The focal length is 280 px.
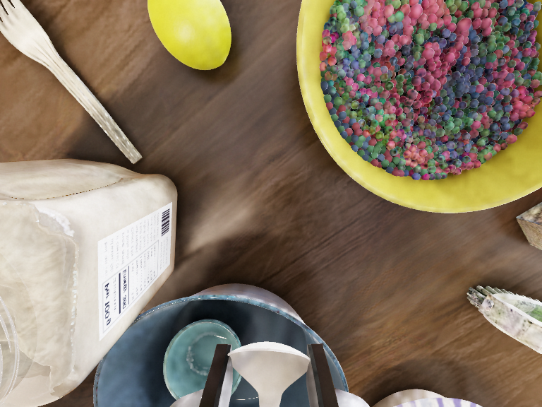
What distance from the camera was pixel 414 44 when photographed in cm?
17.4

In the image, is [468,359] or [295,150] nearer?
[295,150]

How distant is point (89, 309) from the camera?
125mm

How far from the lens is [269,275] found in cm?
24.0

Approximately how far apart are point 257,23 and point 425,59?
11.6 centimetres

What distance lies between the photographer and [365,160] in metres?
0.182

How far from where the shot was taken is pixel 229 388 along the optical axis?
4.67 inches

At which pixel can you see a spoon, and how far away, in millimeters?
(268, 363), 138 millimeters

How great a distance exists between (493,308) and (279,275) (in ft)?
0.537

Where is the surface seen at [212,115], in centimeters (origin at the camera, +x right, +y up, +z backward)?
(-4.5, 6.7, -21.4)

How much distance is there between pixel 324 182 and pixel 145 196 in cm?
13.1

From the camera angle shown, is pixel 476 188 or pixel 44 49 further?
pixel 44 49

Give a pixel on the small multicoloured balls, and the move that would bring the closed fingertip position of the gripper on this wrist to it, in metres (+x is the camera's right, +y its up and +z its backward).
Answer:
[451,103], offset (0.117, 0.138, -0.048)

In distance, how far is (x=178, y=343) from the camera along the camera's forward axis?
232mm

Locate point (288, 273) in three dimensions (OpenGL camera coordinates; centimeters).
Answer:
(1.5, -6.0, -23.9)

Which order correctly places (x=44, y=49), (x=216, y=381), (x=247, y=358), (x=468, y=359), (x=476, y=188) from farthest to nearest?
1. (x=468, y=359)
2. (x=44, y=49)
3. (x=476, y=188)
4. (x=247, y=358)
5. (x=216, y=381)

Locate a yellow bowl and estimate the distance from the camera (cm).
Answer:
(494, 187), 16.5 cm

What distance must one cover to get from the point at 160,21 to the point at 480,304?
12.17 inches

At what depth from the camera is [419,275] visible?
23.7 cm

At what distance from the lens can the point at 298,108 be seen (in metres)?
0.211
